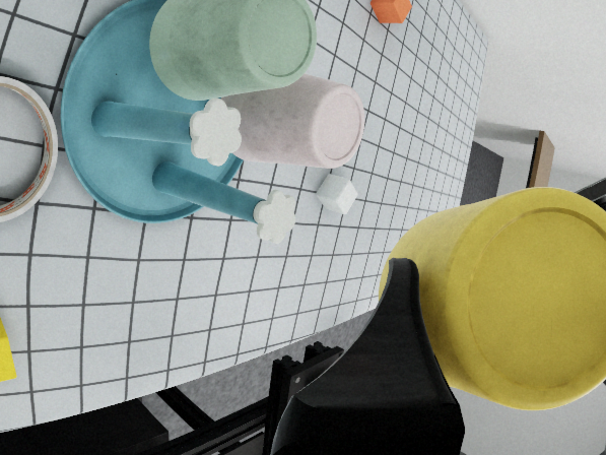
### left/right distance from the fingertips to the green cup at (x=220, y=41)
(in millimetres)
113 millimetres to the left.

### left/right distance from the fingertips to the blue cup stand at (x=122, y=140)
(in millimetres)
219 millimetres to the left.

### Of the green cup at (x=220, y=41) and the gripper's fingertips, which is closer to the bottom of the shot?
The gripper's fingertips.

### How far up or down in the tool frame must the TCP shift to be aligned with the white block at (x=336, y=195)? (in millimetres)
110 millimetres down.

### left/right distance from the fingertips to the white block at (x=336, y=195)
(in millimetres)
69 millimetres to the left.

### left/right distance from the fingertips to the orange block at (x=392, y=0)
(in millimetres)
4 millimetres to the left.

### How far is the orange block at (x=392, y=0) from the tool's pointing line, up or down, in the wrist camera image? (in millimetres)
112 millimetres up.

